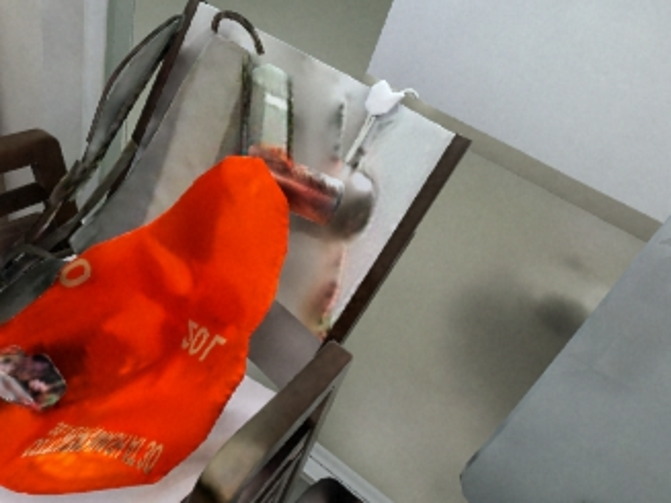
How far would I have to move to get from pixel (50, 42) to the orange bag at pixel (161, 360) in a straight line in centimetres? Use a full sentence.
The vector from pixel (50, 42) to the orange bag at pixel (161, 360) has a length of 61.0 cm.
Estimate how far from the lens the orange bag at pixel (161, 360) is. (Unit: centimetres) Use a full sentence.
The camera sees the orange bag at pixel (161, 360) at a depth of 70.3 cm.
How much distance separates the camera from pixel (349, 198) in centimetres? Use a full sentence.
In this image, the depth of pixel (349, 198) is roughly 80.5 cm.
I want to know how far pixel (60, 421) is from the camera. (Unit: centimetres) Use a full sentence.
The picture puts pixel (60, 421) at a depth of 64.7 cm.
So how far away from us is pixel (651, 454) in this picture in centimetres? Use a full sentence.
Along the camera's viewing axis, pixel (651, 454) is 68.4 cm out.
